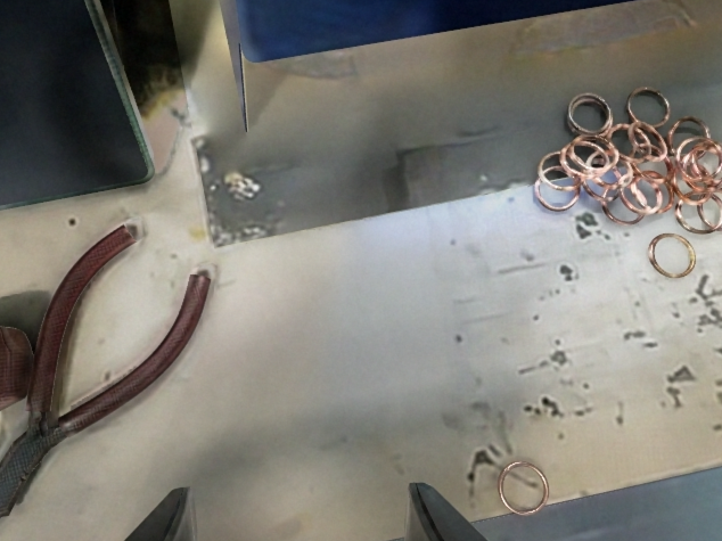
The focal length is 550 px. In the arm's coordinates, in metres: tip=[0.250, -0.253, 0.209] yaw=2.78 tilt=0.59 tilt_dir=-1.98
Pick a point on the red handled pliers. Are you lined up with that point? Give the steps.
Red handled pliers: at (75, 420)
Going straight down, the gripper lands at: (285, 447)
Error right in the picture ≈ -0.081 m
Error up in the picture ≈ 0.013 m
Picture right, in the arm's axes = (cos(yaw), sin(yaw)) = (cos(2.78), sin(2.78)) = (-0.935, 0.354)
Picture up, in the arm's axes = (-sin(yaw), cos(yaw)) = (-0.354, -0.935)
Move = error right × picture right + error up × picture up = -0.081 × (-0.935, 0.354) + 0.013 × (-0.354, -0.935) = (0.071, -0.041) m
New position = tip + move = (0.250, -0.253) + (0.071, -0.041) = (0.321, -0.294) m
Distance to move = √(0.071² + (-0.041)²) = 0.082 m
Lined up (within 0.02 m)? 0.082 ≥ 0.02, so no
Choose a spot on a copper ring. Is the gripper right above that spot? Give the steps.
Copper ring: at (503, 473)
Going straight down, the gripper lands at: (285, 447)
Error right in the picture ≈ 0.087 m
Error up in the picture ≈ -0.013 m
Picture right, in the arm's axes = (cos(yaw), sin(yaw)) = (cos(2.78), sin(2.78)) = (-0.935, 0.354)
Picture up, in the arm's axes = (-sin(yaw), cos(yaw)) = (-0.354, -0.935)
Move = error right × picture right + error up × picture up = 0.087 × (-0.935, 0.354) + (-0.013) × (-0.354, -0.935) = (-0.077, 0.043) m
New position = tip + move = (0.250, -0.253) + (-0.077, 0.043) = (0.173, -0.210) m
Distance to move = √((-0.077)² + 0.043²) = 0.088 m
Lined up (within 0.02 m)? 0.088 ≥ 0.02, so no
